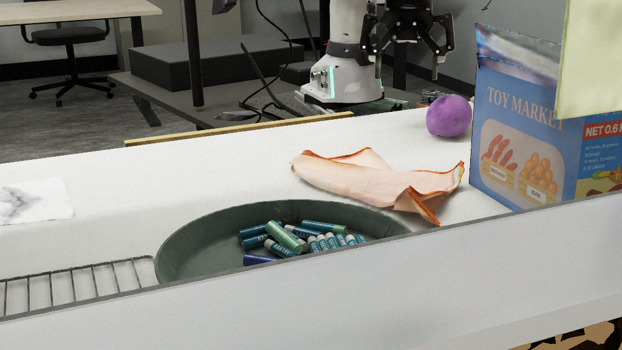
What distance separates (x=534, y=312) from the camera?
23.23 inches

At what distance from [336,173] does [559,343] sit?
14.48 inches

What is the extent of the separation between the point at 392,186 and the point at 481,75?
6.99 inches

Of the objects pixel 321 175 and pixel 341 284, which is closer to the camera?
pixel 341 284

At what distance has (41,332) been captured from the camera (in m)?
0.424

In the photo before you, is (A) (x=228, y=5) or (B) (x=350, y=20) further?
(B) (x=350, y=20)

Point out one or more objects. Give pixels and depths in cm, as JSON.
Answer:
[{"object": "battery", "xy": [298, 249], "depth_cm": 68.8}, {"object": "peach folded sheet", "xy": [372, 173], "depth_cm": 89.2}, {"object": "wire rack", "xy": [118, 260], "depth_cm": 69.3}, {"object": "white paper", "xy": [17, 208], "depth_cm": 82.7}, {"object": "purple plum", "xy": [458, 116], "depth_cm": 104.4}]

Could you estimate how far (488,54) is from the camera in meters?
0.794

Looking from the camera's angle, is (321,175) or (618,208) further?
(321,175)

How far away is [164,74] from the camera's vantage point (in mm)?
2030

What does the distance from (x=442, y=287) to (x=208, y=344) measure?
0.631 ft

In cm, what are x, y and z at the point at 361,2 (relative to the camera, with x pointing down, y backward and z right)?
(-39.0, -151.7, 11.5)

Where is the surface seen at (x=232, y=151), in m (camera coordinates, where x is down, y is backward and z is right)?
(-0.036, -1.027, -0.121)

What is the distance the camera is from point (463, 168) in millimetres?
865

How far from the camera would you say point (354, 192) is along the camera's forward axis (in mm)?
837

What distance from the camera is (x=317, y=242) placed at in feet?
2.306

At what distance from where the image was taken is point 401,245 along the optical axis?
20.06 inches

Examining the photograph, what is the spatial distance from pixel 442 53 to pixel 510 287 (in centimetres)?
57.9
